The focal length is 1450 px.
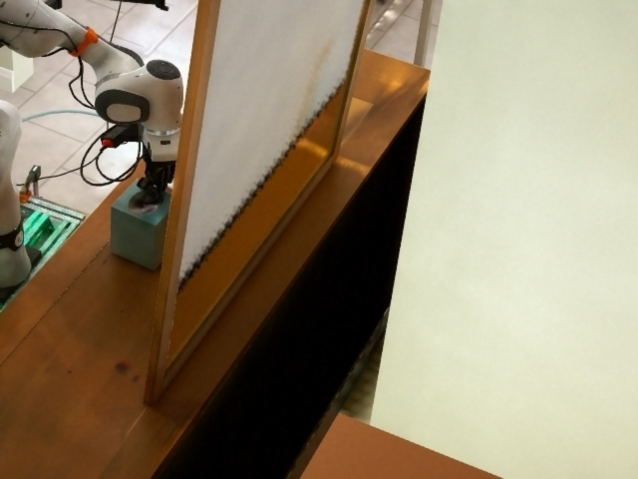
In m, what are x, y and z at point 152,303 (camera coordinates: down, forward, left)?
(0.136, 3.077, 0.353)

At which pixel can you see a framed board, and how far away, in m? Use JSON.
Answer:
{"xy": [292, 64], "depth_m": 2.802}

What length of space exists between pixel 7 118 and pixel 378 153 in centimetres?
94.9

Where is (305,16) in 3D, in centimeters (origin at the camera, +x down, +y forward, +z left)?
(-42.0, 274.5, 2.5)

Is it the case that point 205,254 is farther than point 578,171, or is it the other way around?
point 578,171

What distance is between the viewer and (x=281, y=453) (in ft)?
12.004

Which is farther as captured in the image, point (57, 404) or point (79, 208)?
point (79, 208)

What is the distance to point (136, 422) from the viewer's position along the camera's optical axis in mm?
2834

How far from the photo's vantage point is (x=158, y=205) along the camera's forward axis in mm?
3118

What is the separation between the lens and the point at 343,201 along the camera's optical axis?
3381 mm

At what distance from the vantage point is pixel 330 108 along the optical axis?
3.250m

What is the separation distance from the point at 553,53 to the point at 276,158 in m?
0.629

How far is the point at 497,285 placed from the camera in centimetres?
352.7

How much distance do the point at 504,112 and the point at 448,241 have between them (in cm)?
42.4

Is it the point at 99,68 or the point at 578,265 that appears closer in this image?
the point at 99,68

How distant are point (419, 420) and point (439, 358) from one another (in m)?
0.255

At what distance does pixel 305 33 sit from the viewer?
110.06 inches

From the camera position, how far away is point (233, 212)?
2.857 metres
